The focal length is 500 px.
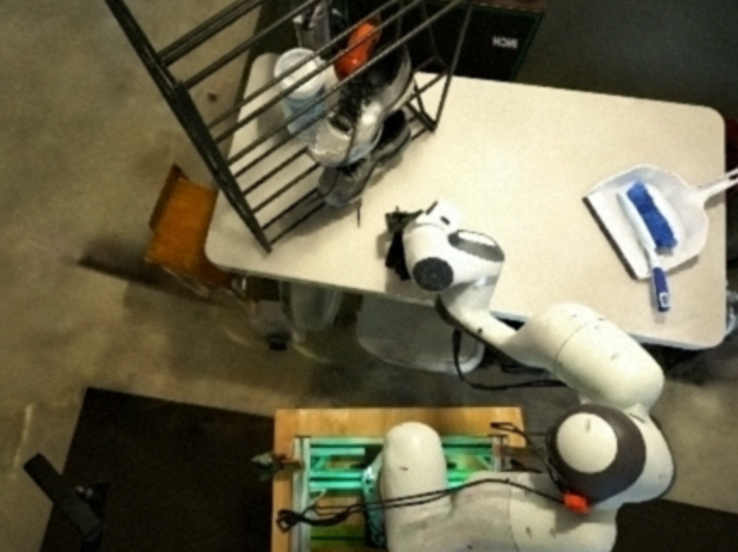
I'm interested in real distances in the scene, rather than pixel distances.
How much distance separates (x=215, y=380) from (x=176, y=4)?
6.080 feet

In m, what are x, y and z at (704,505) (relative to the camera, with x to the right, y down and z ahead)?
(1.212, 0.832, 1.892)

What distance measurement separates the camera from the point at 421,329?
4.644 feet

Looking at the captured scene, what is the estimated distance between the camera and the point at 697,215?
118.7 centimetres

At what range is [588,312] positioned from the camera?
0.74 metres

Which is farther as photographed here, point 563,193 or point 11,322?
point 11,322

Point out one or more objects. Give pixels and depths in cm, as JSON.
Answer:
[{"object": "white dustpan", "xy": [687, 229], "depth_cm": 121.9}, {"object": "small wooden furniture", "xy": [190, 227], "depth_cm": 154.6}]

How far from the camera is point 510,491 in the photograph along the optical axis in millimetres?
697

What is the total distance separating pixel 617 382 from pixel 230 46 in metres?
2.30

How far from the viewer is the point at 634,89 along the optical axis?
2295 millimetres

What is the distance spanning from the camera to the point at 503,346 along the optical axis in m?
0.85

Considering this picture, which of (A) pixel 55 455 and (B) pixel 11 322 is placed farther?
(B) pixel 11 322

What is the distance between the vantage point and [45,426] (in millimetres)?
1898

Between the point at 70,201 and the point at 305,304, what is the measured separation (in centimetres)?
134.2

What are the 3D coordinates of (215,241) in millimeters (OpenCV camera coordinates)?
(-381, -86, 1201)

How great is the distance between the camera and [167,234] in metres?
1.54

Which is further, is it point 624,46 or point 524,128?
point 624,46

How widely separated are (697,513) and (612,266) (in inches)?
49.70
